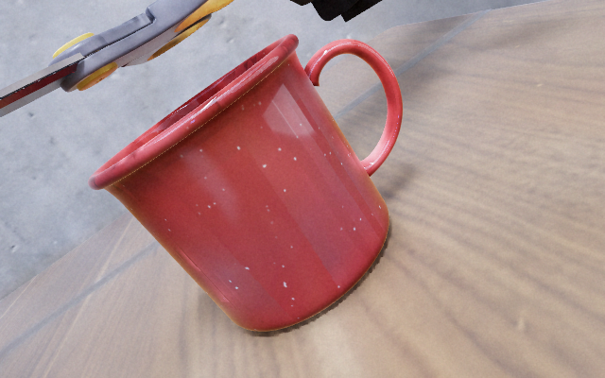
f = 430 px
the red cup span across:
10.4 centimetres
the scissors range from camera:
14.2 centimetres
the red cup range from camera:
12.8 centimetres
